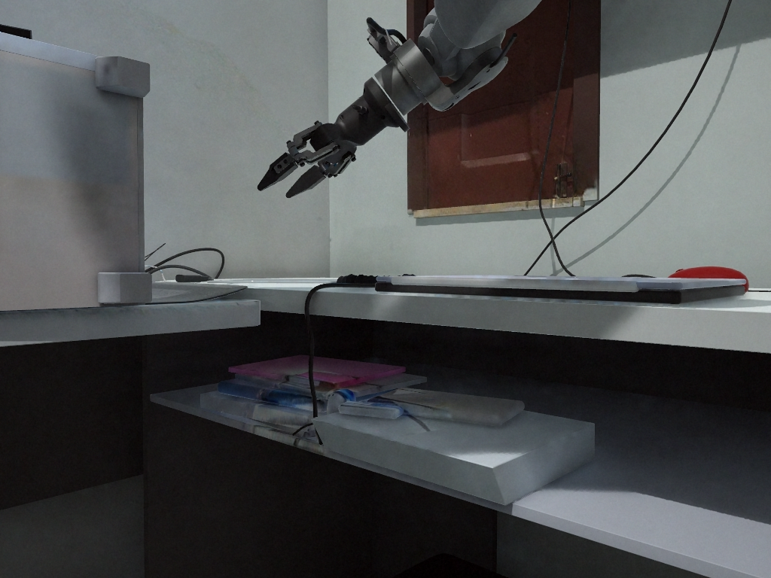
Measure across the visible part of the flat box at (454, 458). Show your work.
Physical span: about 27.8 cm
Endpoints: (358, 459), (594, 457)
Apparent span = sqrt((594 - 358)^2 + (459 - 457)^2) = 236 px
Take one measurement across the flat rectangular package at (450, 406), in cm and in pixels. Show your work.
Physical span: about 18.8 cm
Endpoints: (372, 398), (517, 414)
Apparent span = sqrt((517 - 372)^2 + (414 - 398)^2) = 146 px
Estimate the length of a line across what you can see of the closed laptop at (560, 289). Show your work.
Physical span: about 41.5 cm
Endpoints: (375, 286), (744, 292)
Apparent span = sqrt((744 - 375)^2 + (292 - 286)^2) = 369 px
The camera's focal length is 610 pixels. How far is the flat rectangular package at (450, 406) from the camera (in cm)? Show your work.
Distance = focal length * physical span / apparent span = 610 * 18.8 / 146 = 78.5 cm
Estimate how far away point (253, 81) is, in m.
1.54
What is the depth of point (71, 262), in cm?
65.0
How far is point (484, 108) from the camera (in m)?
1.39
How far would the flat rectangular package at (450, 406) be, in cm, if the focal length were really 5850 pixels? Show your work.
Distance = focal length * physical span / apparent span = 5850 * 18.8 / 146 = 753.3 cm
